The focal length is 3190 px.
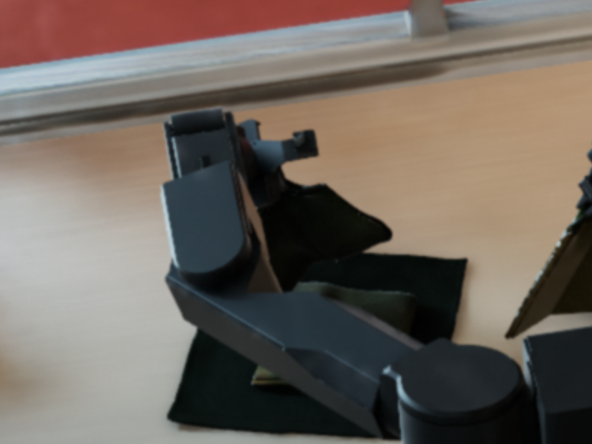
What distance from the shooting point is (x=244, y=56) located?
4.153 meters

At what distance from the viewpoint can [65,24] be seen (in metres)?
4.100

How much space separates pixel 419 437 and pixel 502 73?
1.262 metres

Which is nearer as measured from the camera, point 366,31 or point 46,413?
point 46,413

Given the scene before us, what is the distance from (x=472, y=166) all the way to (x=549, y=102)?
158mm

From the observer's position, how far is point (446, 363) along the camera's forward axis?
305.1cm

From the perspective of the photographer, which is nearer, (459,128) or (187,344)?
(187,344)

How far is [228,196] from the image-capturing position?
3319mm

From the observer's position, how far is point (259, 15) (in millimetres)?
4133

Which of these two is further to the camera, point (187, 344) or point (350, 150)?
point (350, 150)

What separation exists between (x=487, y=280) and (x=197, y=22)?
0.550m

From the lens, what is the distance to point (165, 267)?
154.92 inches

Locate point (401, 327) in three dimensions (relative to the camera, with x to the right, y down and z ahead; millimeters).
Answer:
(126, 126, 3790)

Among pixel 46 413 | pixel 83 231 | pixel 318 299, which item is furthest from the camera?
pixel 83 231

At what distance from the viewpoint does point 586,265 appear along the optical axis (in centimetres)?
374.1

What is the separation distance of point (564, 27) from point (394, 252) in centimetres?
44.9

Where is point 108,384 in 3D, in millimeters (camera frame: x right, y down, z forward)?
(-222, 192, 3786)

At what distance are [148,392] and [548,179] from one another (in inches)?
23.64

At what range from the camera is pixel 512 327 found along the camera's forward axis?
3.715 m

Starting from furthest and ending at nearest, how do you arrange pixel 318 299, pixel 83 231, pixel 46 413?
pixel 83 231
pixel 46 413
pixel 318 299

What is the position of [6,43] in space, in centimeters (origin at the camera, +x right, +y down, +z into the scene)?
(-37.2, -22.9, 410.7)

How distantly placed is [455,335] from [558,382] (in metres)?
0.797

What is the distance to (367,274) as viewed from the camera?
3890mm
